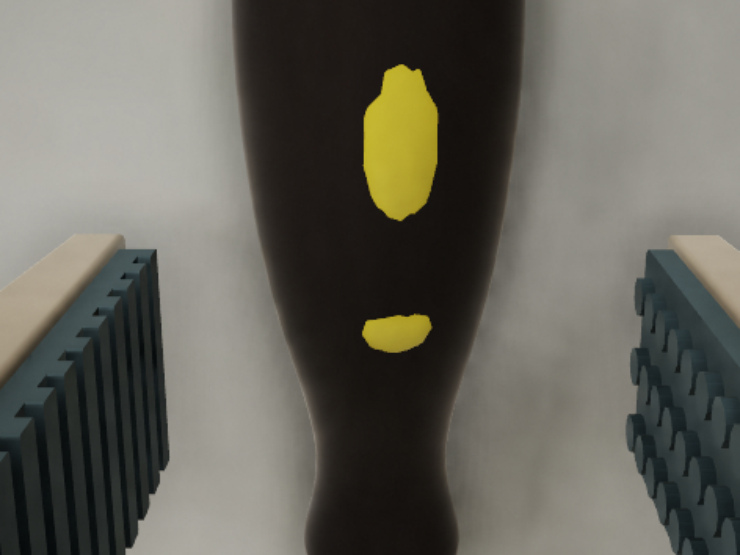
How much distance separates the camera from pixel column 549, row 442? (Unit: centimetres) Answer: roughly 13.0 cm
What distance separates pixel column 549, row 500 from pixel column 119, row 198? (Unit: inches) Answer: roughly 2.4 in
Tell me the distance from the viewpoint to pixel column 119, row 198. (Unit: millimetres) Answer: roughly 115 mm
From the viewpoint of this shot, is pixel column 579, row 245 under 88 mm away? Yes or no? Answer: no
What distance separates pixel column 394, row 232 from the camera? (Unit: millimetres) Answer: roughly 90 mm
